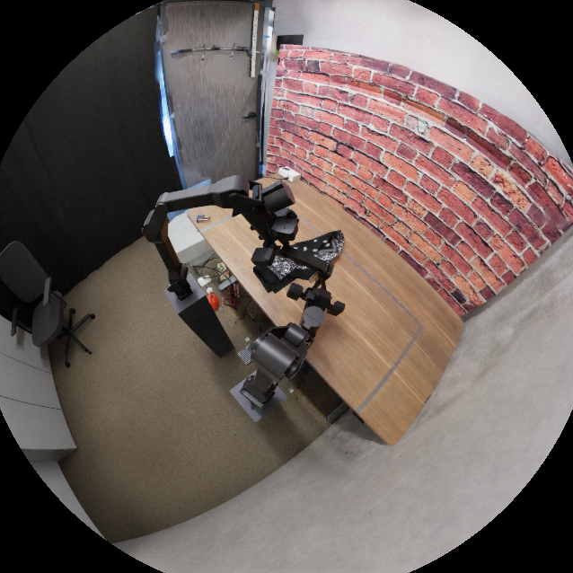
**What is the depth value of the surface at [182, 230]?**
1.888 m.

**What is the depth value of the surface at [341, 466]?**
0.689 m.

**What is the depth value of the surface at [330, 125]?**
0.862 m.

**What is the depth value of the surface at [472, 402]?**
0.408 m.

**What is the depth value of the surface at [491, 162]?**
0.417 m.

